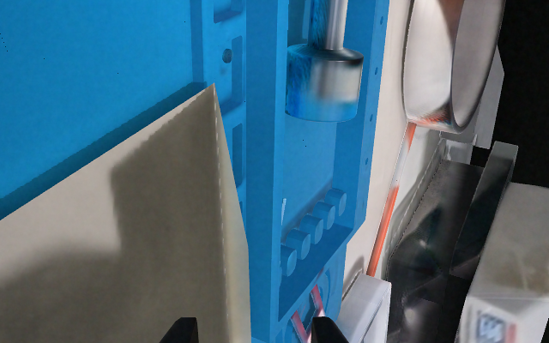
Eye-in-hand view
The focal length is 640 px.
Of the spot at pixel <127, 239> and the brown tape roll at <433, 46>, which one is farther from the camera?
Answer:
brown tape roll at <433, 46>
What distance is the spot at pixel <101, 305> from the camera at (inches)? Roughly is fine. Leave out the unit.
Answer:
4
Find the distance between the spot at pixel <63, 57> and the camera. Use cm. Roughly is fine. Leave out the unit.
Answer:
9
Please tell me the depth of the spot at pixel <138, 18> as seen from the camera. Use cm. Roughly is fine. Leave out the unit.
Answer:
10
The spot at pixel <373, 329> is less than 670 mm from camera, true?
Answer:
Yes.
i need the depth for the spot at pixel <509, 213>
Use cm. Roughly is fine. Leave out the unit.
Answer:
31
